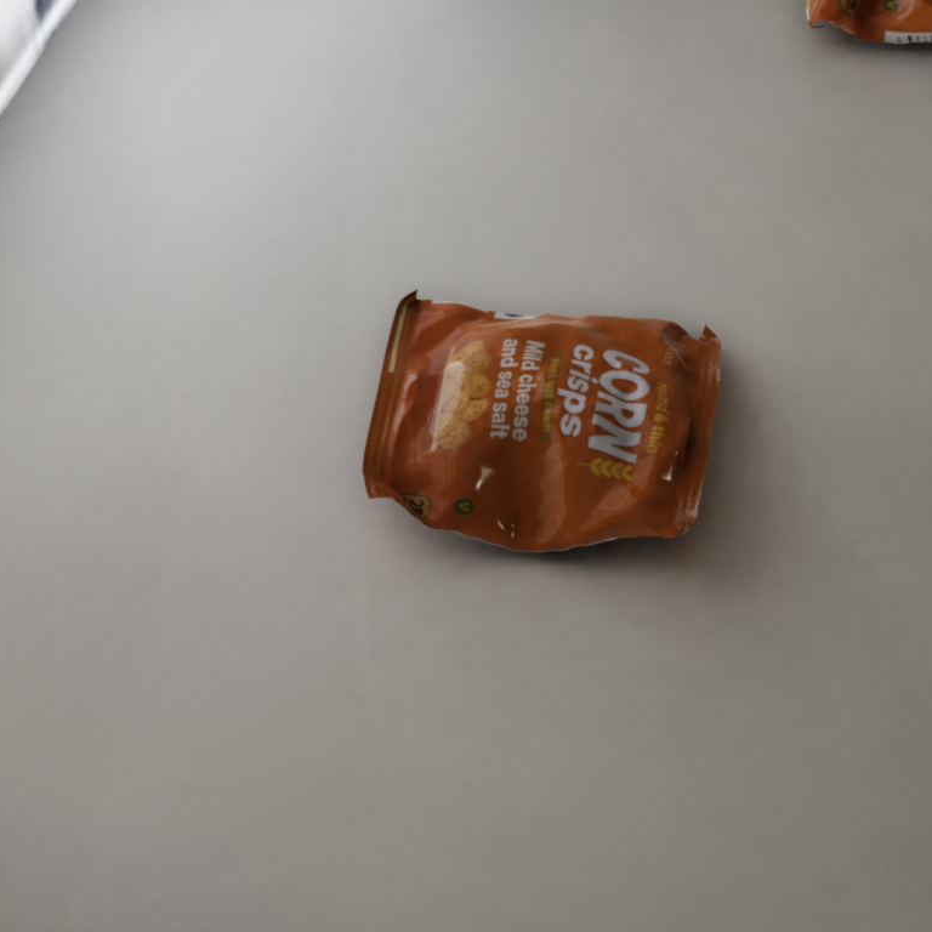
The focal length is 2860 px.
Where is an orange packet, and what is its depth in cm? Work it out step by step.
Location: (524, 414)
Opposite edges: (373, 409), (708, 449)
Size in pixels = √((708 - 373)² + (449 - 409)²) = 337 px
Real size ≈ 14.7 cm
Distance from the camera = focal length × real size / size in pixels = 2860 × 14.7 / 337 = 124.8 cm
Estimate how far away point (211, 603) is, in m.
1.214
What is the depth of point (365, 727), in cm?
116.5
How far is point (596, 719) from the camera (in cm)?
116.1
